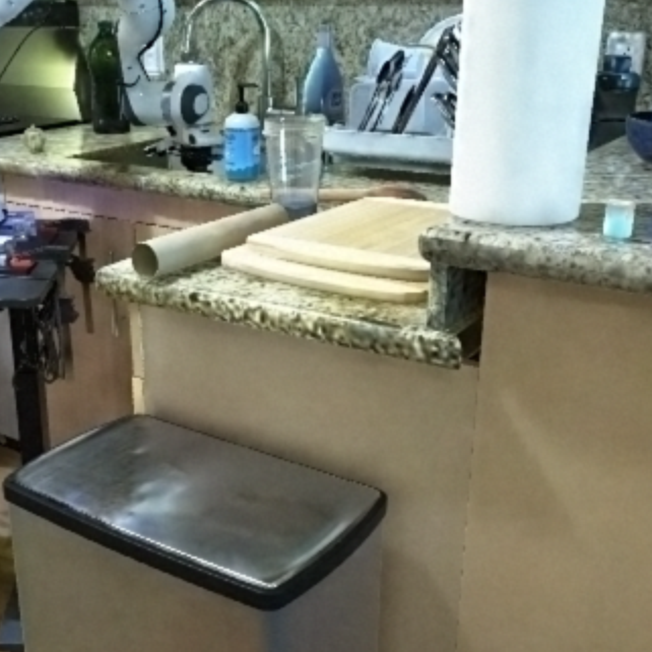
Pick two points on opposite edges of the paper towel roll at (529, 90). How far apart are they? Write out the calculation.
Real size ≈ 13.4 cm
Edges: (457, 85), (592, 95)
Apparent size = √((592 − 457)² + (95 − 85)²) = 135 px
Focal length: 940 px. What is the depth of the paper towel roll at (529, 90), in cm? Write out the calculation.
Distance from the camera = focal length × real size / apparent size = 940 × 13.4 / 135 = 93.3 cm
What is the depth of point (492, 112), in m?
0.94
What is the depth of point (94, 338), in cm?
218.9
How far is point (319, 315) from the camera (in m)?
1.08
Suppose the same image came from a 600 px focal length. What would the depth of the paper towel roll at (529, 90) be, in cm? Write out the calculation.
Distance from the camera = focal length × real size / apparent size = 600 × 13.4 / 135 = 59.6 cm
